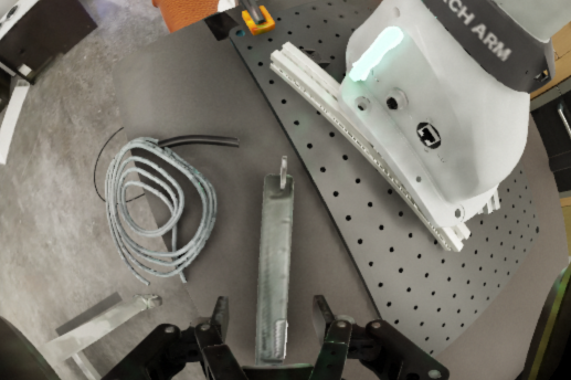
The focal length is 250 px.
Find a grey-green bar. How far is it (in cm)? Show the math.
Location: (283, 218)
Endpoints: (259, 260), (290, 261)
Span in pixels = sqrt((290 - 259)^2 + (261 - 260)^2) = 31 px
Actual span: about 2.4 cm
Distance from the camera = focal length * actual span / span in pixels = 250 * 2.4 / 31 = 19.4 cm
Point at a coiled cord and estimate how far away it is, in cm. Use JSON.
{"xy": [209, 213], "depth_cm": 20.7}
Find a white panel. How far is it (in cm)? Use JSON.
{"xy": [6, 141], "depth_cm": 104.9}
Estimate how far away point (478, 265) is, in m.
0.196
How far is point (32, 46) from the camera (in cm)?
94.1
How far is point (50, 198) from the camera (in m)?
0.979
